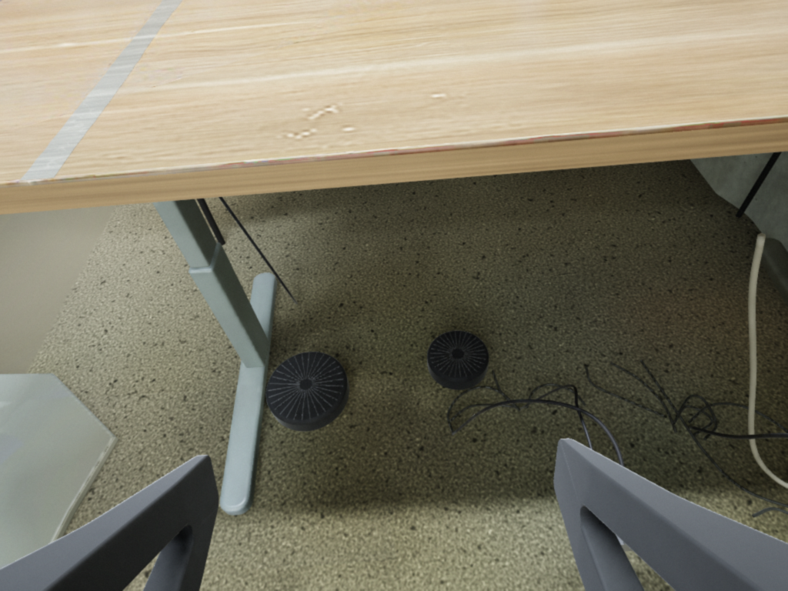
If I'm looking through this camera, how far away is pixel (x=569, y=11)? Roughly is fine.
41 centimetres

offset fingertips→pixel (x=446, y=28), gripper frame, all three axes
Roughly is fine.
6 centimetres right, 14 centimetres up and 37 centimetres forward

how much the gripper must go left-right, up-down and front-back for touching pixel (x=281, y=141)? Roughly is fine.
7 centimetres left, 6 centimetres up and 25 centimetres forward

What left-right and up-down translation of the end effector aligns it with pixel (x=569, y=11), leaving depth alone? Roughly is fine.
16 centimetres right and 15 centimetres up

